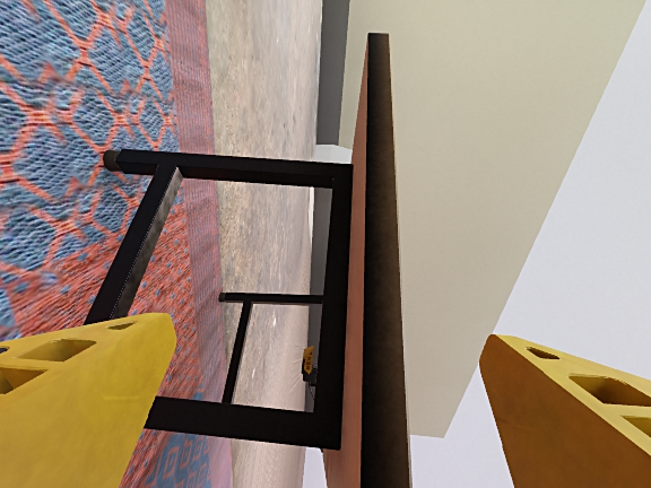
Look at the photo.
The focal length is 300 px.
1. camera to point [556, 388] distance pls
[inches] Return JSON.
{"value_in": 2.5}
2. Find the depth of point [196, 411]. [inches] Return JSON.
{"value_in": 8.5}
3. How far away from the viewer does the light wooden table @ [369, 259] sit in inches? Return JSON.
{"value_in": 6.3}
